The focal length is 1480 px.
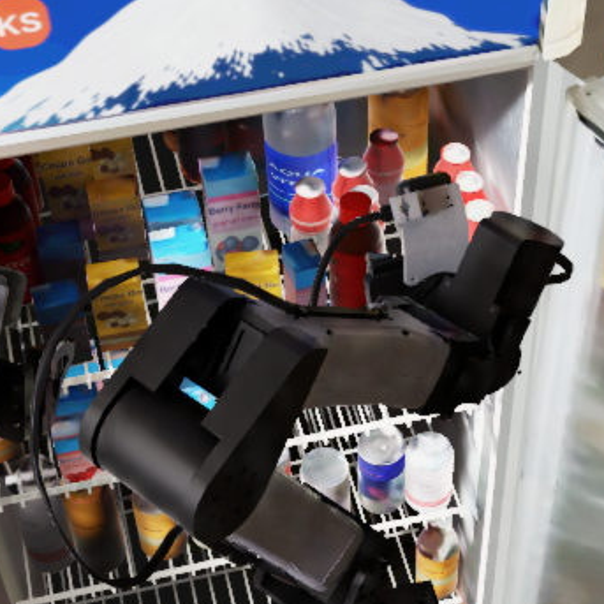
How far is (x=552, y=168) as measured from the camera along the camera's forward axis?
1.216 m

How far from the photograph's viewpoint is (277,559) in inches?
37.38

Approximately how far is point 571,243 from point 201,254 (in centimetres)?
31.5

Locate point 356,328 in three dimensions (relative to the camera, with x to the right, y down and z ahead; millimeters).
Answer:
(33, 16, 903)

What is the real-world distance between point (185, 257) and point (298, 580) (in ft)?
1.176

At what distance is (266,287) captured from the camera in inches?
51.97

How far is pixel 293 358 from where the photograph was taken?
0.799 m

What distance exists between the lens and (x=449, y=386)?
0.995 m

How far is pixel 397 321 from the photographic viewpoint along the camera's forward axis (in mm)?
960

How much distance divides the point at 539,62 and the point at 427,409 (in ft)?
1.079

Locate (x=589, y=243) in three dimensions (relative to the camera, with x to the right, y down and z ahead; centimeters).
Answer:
(23.4, -4.7, 120.4)

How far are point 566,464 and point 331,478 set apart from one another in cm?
27.0

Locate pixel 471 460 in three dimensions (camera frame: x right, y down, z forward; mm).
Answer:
(190, 178, 1659)

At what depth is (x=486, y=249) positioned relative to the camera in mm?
1029

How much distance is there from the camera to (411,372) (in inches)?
37.53

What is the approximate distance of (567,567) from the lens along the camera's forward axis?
1.493m
